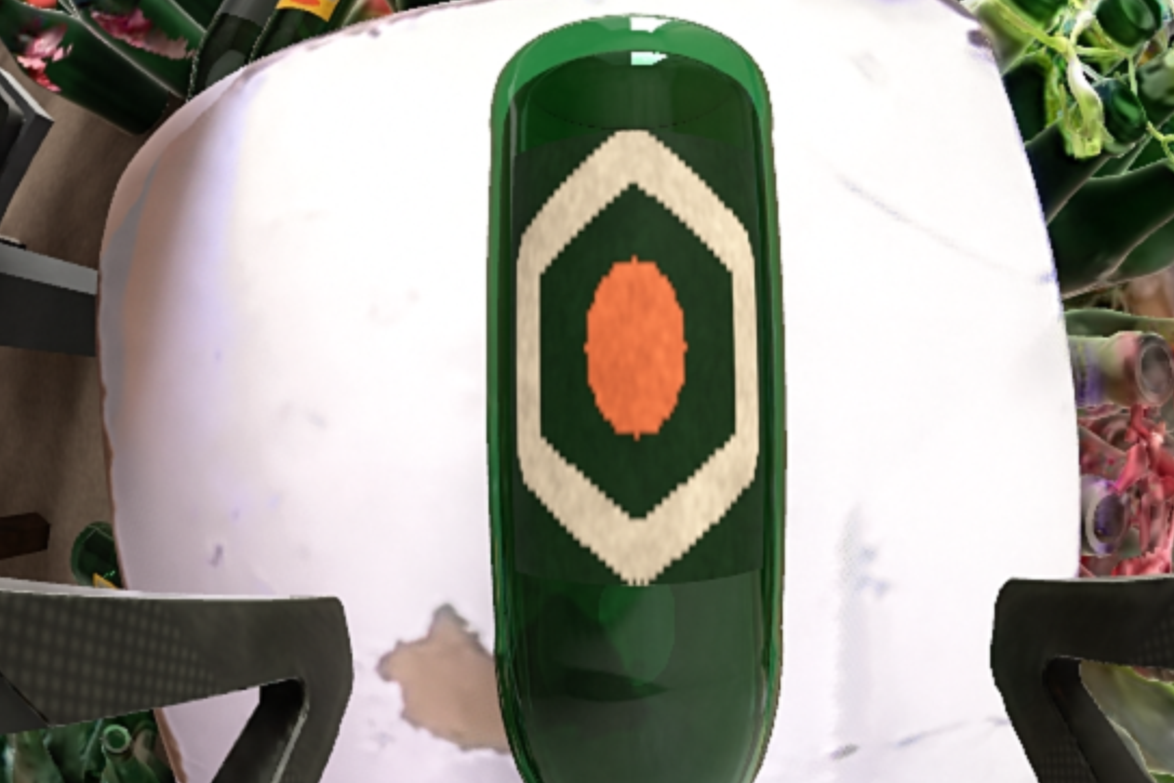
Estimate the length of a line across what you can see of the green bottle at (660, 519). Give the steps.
Actual size ≈ 5.9 cm
Edges: (489, 519), (786, 519)
Size in pixels = 786 - 489 = 297 px
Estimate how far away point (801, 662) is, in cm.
16.9
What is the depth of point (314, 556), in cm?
17.1
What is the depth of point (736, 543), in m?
0.109
